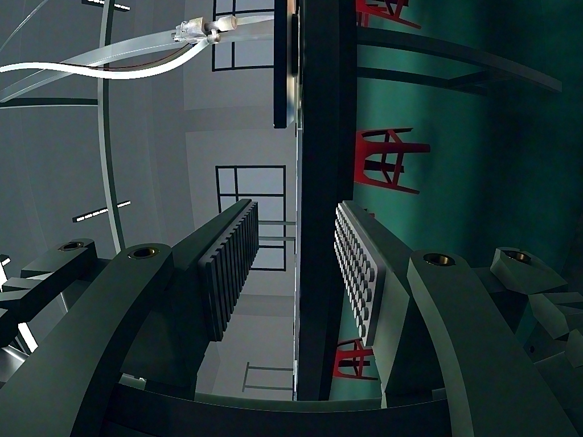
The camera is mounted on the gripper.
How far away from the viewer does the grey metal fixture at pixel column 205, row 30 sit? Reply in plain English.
About 40.5 cm.

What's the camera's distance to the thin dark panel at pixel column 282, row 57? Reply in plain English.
Around 14.4 cm.

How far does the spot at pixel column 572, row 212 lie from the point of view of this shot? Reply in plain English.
Roughly 46.9 cm from the viewpoint.

